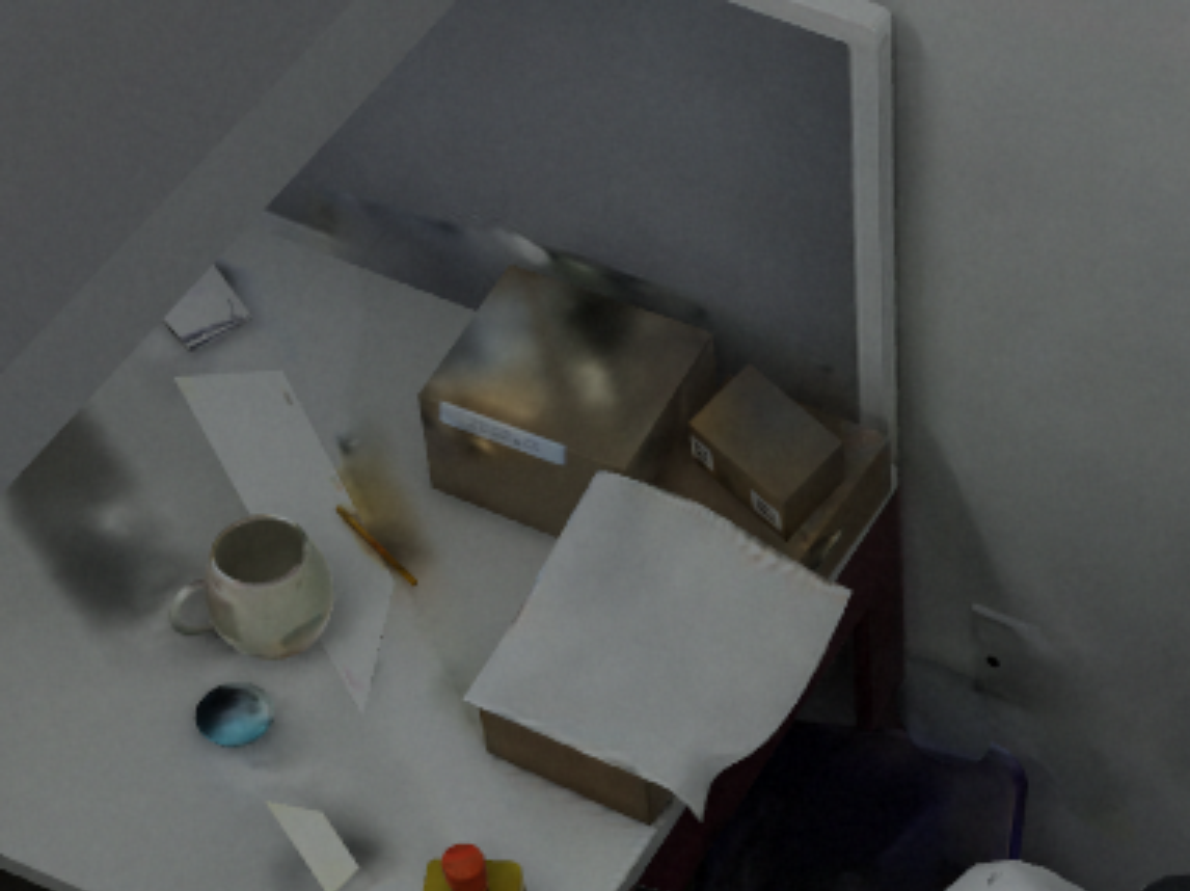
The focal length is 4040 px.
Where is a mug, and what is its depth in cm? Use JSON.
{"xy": [291, 584], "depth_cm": 367.7}
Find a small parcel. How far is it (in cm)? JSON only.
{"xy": [789, 465], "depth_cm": 372.0}
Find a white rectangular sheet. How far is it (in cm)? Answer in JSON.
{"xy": [655, 633], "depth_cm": 364.5}
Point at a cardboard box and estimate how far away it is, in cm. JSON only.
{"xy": [521, 400], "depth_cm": 375.9}
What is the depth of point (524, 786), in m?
3.665
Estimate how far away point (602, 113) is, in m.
3.688
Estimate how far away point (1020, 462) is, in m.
3.876
